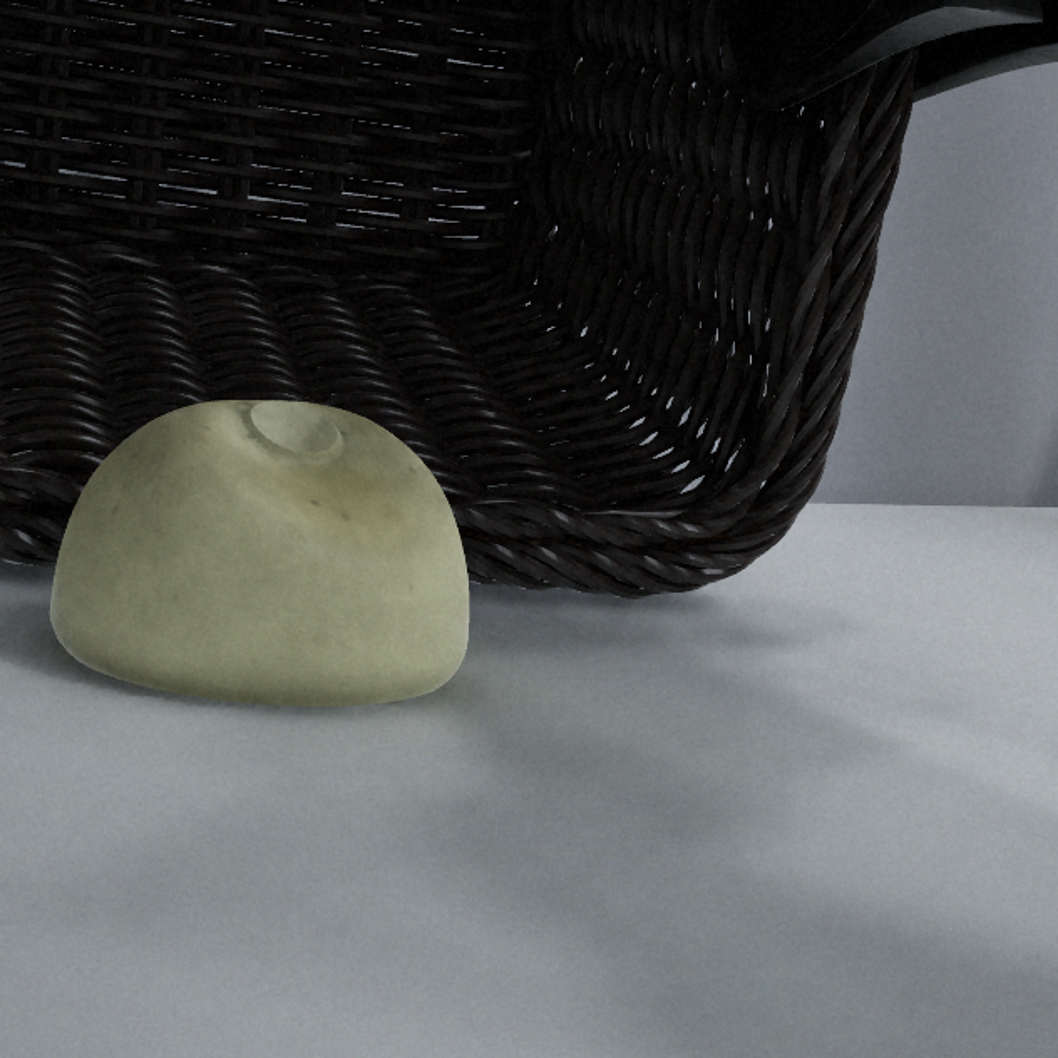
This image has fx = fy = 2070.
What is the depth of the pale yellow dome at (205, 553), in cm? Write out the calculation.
Physical size ~ 6.0 cm
Edges: (59, 553), (463, 553)
Size in pixels = 463 - 59 = 404 px
Distance from the camera = focal length * physical size / size in pixels = 2070 * 6.0 / 404 = 30.7 cm
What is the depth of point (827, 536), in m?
0.54
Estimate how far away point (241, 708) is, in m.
0.30
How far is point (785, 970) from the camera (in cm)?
22.3
